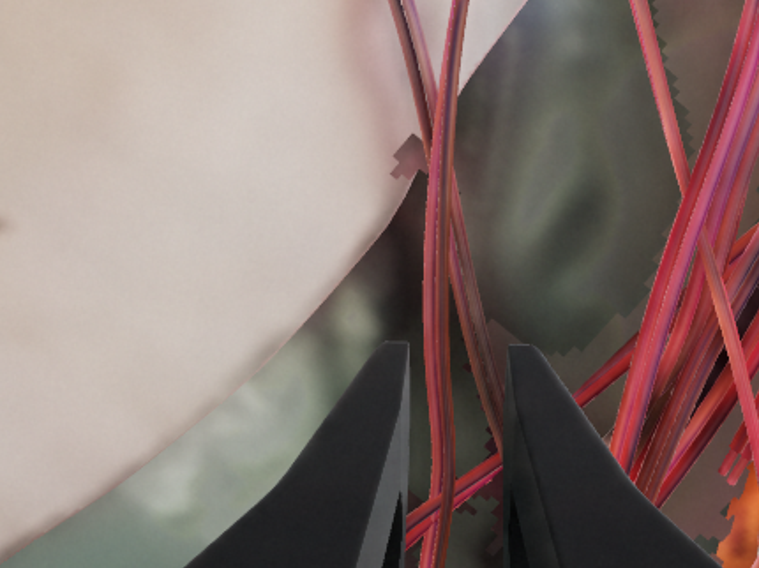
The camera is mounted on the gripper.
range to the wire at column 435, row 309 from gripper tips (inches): 0.7
